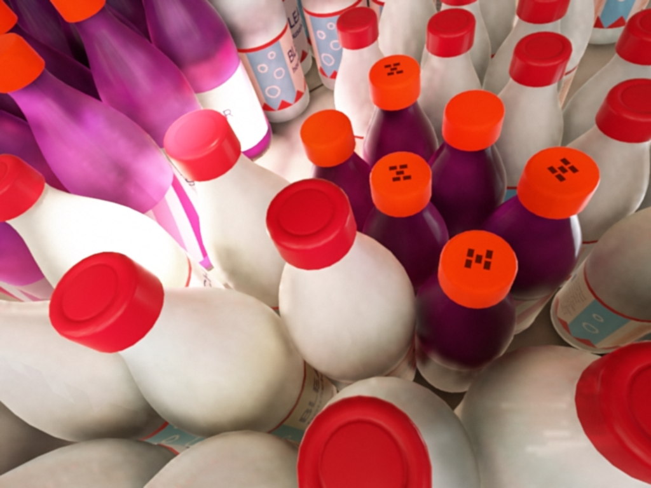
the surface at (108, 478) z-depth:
6.0 inches
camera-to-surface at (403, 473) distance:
3.1 inches
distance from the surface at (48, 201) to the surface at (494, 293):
8.1 inches
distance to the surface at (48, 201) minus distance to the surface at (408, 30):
-5.2 inches
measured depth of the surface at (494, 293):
5.9 inches
